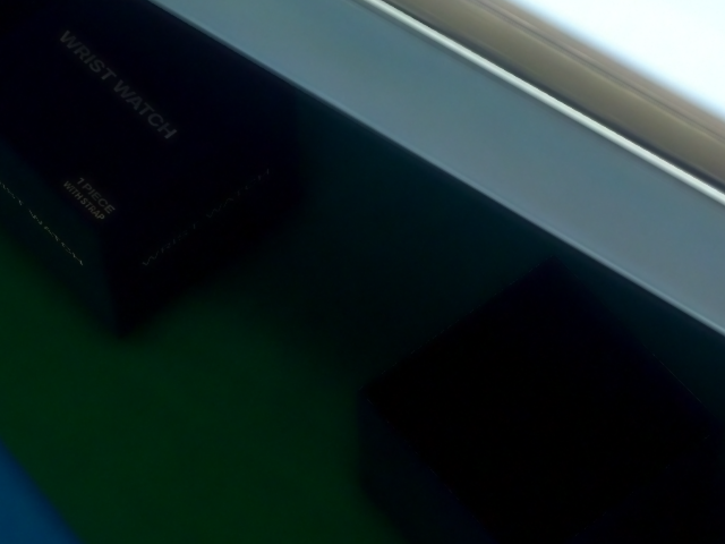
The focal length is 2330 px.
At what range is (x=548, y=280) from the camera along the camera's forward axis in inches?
32.03

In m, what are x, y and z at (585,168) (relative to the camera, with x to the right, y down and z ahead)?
(0.038, -0.018, 0.401)

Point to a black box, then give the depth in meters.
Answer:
(129, 220), 0.819 meters

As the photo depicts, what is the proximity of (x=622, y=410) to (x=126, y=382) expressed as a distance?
191 mm

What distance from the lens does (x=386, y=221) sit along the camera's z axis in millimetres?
898

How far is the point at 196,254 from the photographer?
870 millimetres

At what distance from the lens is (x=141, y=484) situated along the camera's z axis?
84.0cm

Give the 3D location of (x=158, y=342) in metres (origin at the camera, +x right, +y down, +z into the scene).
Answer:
(-0.076, 0.026, 0.871)

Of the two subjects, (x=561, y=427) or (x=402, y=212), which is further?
(x=402, y=212)

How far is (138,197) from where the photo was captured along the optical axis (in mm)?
818

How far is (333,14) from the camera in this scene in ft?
1.366

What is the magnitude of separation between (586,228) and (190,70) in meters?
0.448

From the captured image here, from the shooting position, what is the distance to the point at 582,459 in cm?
77.6

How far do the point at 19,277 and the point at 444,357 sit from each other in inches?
7.25

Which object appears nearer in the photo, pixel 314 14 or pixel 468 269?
pixel 314 14

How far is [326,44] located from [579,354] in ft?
1.268

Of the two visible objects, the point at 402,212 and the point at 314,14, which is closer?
the point at 314,14

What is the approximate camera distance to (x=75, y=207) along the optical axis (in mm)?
816
